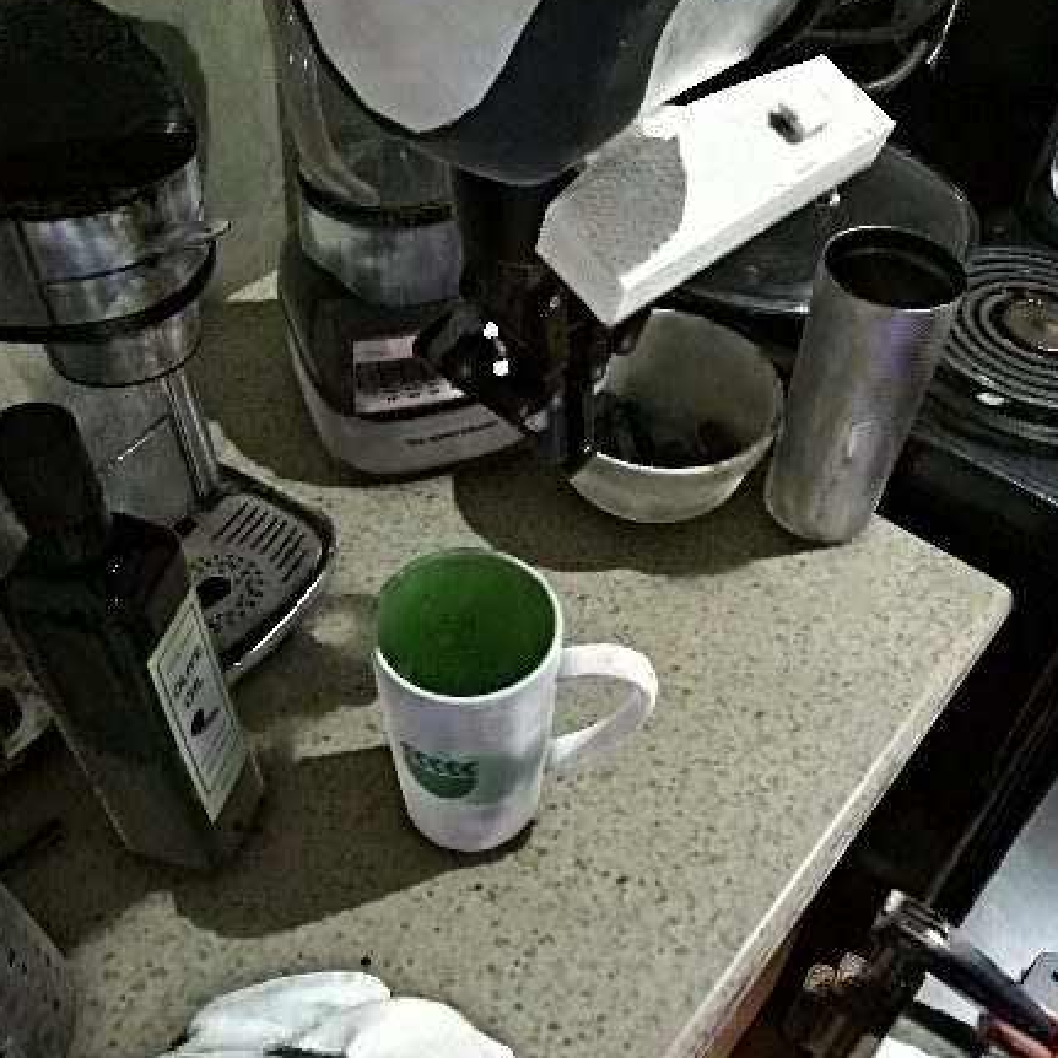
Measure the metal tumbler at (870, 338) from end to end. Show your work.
True size ≈ 19.9 cm
Edges: (804, 537), (907, 228)
Apparent size = √((907 − 804)² + (537 − 228)²) = 326 px
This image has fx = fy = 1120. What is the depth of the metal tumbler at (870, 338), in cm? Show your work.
Depth = focal length × true size ÷ apparent size = 1120 × 19.9 ÷ 326 = 68.4 cm
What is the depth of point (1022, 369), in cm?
76.8
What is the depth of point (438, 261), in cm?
70.0
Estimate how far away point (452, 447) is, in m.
0.739
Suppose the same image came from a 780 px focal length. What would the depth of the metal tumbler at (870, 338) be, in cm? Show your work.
Depth = focal length × true size ÷ apparent size = 780 × 19.9 ÷ 326 = 47.6 cm
